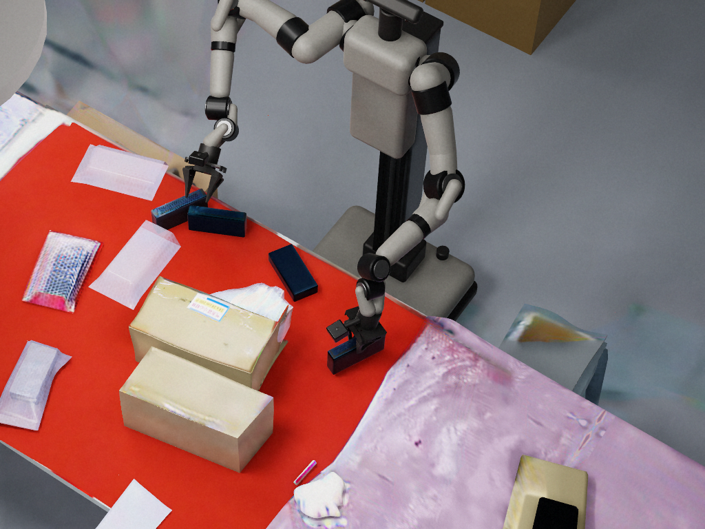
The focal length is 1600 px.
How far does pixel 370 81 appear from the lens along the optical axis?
408.1cm

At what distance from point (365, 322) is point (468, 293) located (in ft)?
3.75

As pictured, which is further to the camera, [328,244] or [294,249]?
[328,244]

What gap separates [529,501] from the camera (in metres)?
3.85

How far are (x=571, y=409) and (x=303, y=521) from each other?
29.16 inches

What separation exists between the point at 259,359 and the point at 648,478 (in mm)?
994

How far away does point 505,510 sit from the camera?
3.86 meters

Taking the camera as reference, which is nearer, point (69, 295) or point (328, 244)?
point (69, 295)

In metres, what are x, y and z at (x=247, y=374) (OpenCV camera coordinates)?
(-0.253, 0.265, 3.862)

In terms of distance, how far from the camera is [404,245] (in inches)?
153.26

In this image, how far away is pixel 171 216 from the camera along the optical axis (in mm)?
4283

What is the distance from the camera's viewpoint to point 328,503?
383.6cm

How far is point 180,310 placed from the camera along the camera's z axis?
3.96 meters

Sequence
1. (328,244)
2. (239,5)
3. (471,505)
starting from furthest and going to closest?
(328,244)
(239,5)
(471,505)

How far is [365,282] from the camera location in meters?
3.89

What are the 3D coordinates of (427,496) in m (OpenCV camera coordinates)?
(0.181, 0.560, 3.871)

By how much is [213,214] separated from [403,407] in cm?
74.4
